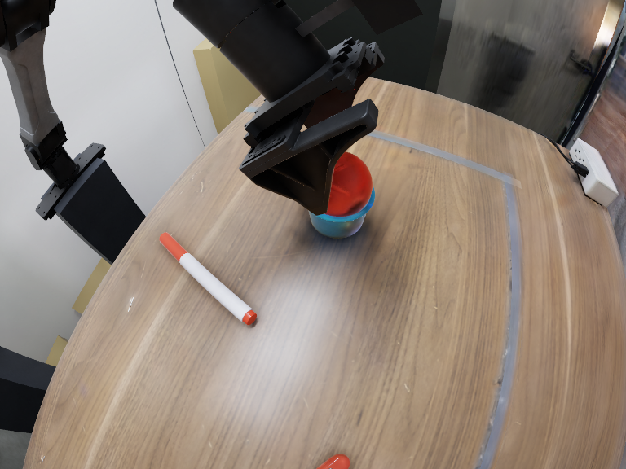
Query: How far off is the light blue cup at pixel <332, 229> from whoever took this picture?
Result: 27.3 centimetres
Query: Need the closer of the spot at pixel <544, 173> and the spot at pixel <367, 238> to the camera.
Result: The spot at pixel <367, 238>
Query: I wonder if the white box at pixel <604, 193> is further away from the camera than the spot at pixel <419, 392>. (yes/no)
Result: Yes
